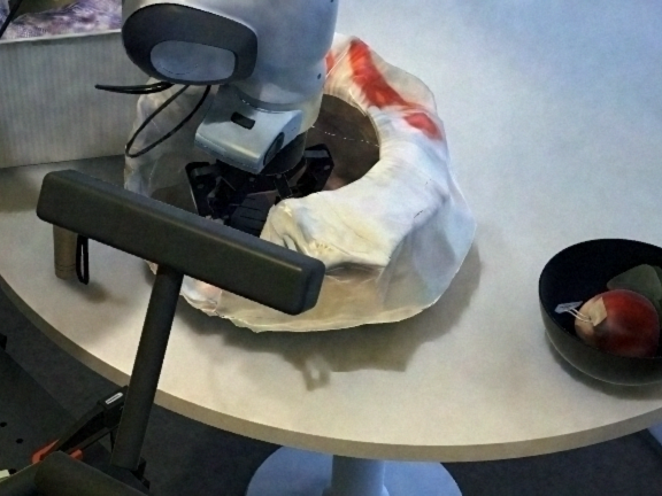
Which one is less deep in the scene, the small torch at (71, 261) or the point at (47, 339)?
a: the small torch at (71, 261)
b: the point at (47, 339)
a

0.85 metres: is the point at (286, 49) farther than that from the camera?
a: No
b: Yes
b

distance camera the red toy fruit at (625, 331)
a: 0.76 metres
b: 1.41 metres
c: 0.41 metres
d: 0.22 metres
b

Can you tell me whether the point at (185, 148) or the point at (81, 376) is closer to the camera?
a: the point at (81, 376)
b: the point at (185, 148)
b

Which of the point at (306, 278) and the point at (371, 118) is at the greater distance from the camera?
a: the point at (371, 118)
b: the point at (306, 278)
a

